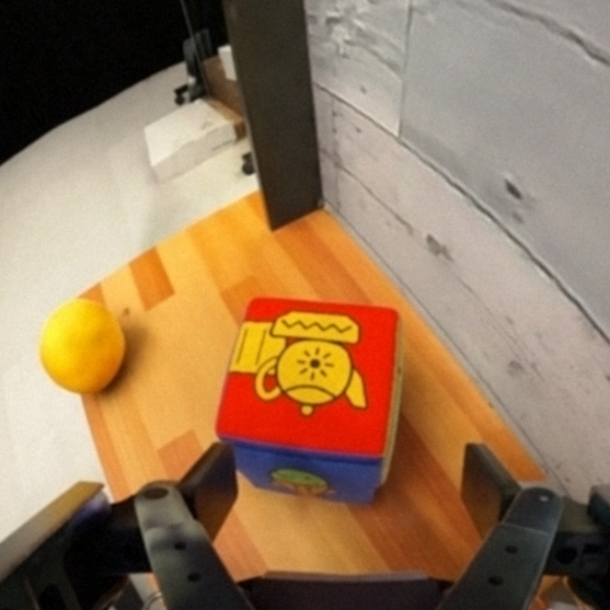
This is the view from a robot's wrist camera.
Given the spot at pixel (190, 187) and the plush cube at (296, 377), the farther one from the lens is the spot at pixel (190, 187).
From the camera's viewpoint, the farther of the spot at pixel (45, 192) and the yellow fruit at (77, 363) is the spot at pixel (45, 192).
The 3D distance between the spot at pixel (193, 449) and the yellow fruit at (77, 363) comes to 9.8 cm.
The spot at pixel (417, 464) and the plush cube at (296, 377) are 10.4 cm apart.
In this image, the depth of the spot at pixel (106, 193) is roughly 139.6 cm.
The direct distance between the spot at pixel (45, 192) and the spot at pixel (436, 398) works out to 192.5 cm.
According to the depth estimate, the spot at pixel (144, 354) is 28.2 cm from the camera.
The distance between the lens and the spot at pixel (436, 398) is 23.4 cm.
